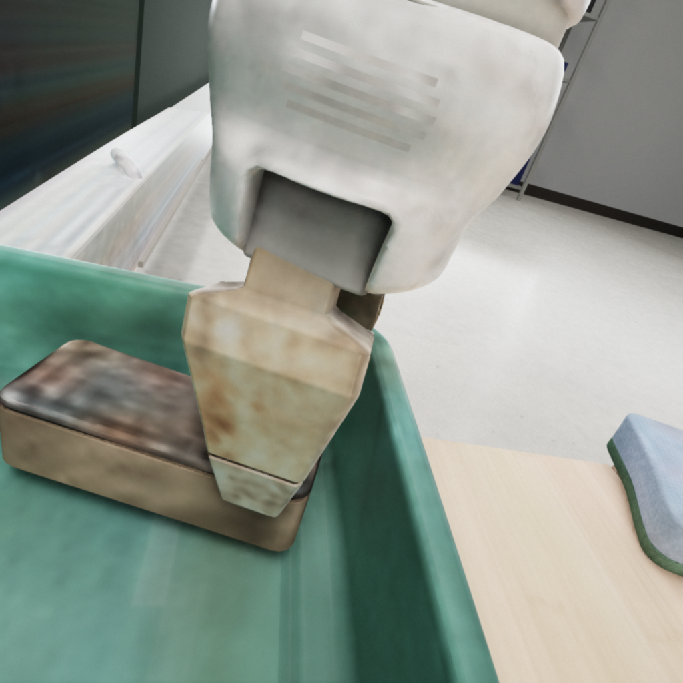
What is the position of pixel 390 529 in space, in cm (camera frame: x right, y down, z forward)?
(1.7, 6.5, 17.2)

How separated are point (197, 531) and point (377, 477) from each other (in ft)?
0.262

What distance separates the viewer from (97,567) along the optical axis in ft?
0.604

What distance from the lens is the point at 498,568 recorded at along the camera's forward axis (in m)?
0.242

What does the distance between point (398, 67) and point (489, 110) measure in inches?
0.78

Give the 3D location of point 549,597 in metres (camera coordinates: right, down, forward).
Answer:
(0.098, 0.121, 0.235)

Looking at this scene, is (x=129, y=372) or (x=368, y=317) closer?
(x=368, y=317)

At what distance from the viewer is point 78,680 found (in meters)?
0.153

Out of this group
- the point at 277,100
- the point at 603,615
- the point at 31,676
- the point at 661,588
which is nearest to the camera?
the point at 277,100

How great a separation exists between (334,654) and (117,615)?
3.07 inches

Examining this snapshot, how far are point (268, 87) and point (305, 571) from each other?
7.08 inches

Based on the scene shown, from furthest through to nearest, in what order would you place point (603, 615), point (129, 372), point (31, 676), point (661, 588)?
point (661, 588), point (603, 615), point (129, 372), point (31, 676)

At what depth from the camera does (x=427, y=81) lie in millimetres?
96

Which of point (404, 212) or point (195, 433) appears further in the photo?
point (195, 433)

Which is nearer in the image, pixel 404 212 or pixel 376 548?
pixel 404 212

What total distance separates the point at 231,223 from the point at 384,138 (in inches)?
1.63

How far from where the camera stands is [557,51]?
0.347ft

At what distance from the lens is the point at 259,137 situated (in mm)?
111

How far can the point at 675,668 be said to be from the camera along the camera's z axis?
0.221 metres

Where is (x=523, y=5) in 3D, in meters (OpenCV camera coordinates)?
(0.038, -0.069, 0.103)

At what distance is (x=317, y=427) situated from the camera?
0.463 feet

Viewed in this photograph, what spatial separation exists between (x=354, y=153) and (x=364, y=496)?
5.62 inches

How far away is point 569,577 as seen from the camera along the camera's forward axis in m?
0.249
